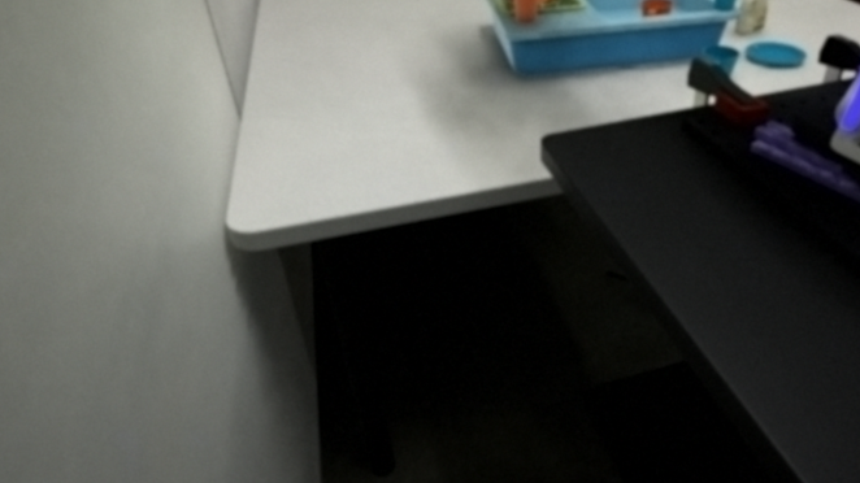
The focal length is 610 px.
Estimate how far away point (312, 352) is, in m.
1.317
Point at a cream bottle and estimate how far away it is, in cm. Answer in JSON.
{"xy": [745, 24], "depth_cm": 112.5}
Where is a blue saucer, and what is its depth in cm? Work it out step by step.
Location: (778, 52)
Edge pixels: (746, 53), (806, 53)
Span in the image = 806 - 746 = 60 px
Actual span ≈ 9.7 cm
Distance = focal length · actual span / span in the image = 610 · 9.7 / 60 = 98.6 cm
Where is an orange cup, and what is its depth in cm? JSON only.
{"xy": [528, 4], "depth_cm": 97.6}
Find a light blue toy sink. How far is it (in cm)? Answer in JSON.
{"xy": [655, 37], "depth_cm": 100.9}
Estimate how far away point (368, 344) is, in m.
0.948
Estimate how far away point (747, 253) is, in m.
0.480
